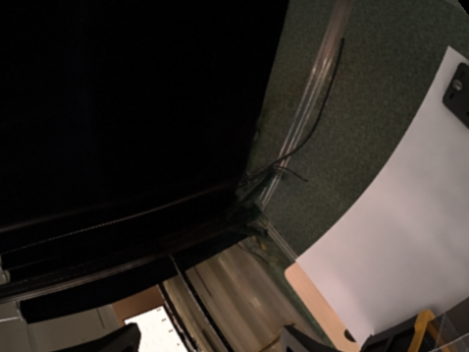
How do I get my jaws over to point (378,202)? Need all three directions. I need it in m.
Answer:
right: 0.255, up: 0.058, forward: 0.156
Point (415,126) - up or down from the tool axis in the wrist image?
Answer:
up
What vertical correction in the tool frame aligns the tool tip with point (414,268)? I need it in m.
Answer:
down: 0.042
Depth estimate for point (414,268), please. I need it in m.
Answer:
0.210
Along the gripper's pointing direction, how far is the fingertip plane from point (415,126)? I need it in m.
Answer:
0.089
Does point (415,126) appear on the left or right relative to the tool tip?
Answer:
right
